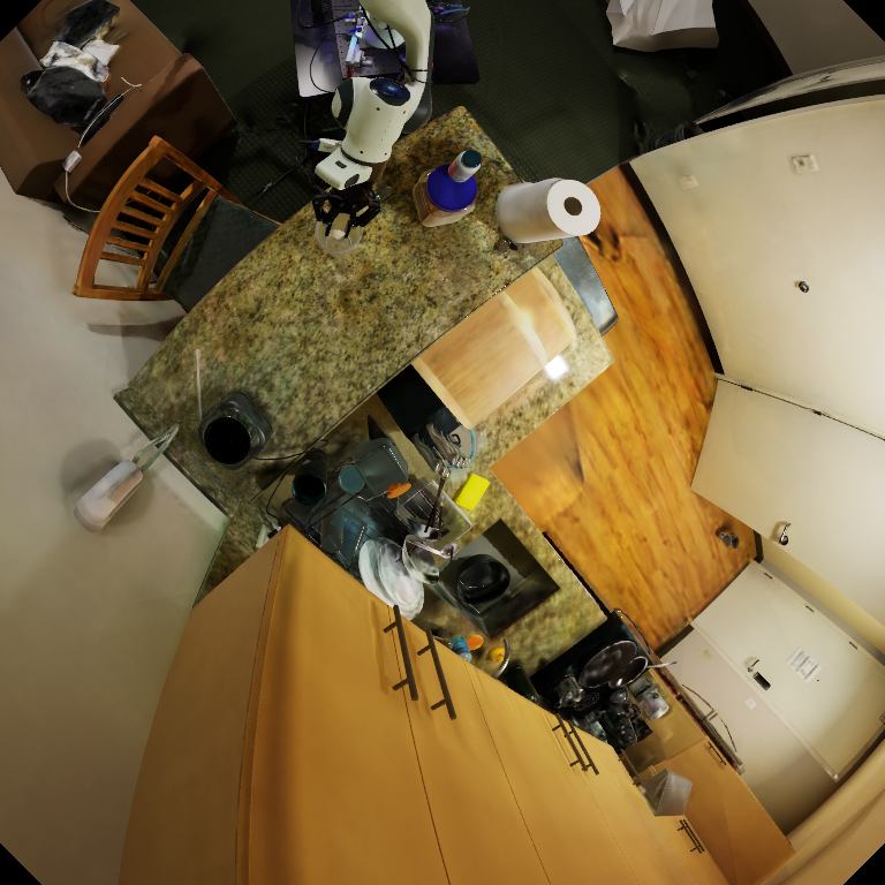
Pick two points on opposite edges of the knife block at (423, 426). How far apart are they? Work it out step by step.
Real size: about 12.6 cm
Edge pixels: (408, 438), (448, 408)
Size in the image = sqrt((448 - 408)^2 + (438 - 408)^2) = 50 px
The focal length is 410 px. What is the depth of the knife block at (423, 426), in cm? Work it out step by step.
Distance = focal length * real size / size in the image = 410 * 12.6 / 50 = 103.3 cm
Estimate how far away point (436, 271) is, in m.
1.000
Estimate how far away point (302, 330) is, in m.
0.977
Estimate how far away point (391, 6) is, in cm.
38.6
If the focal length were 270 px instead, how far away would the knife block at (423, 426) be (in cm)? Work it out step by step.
Distance = focal length * real size / size in the image = 270 * 12.6 / 50 = 68.0 cm
